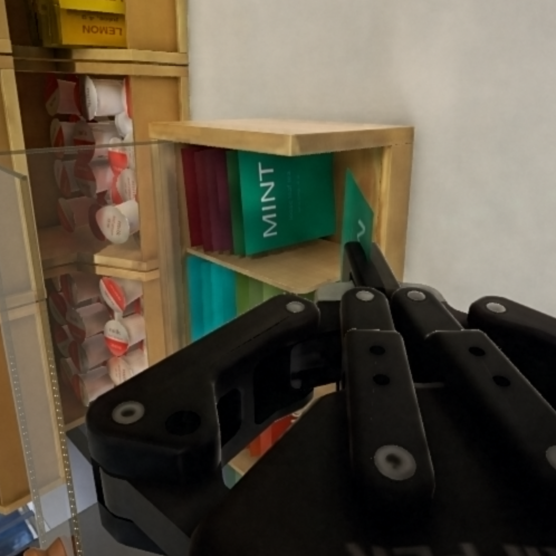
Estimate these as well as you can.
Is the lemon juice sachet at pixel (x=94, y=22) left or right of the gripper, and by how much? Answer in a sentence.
The side-to-side move that centers the gripper on the lemon juice sachet at pixel (x=94, y=22) is 6.2 inches to the left.

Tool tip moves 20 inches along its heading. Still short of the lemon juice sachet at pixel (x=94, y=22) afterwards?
no

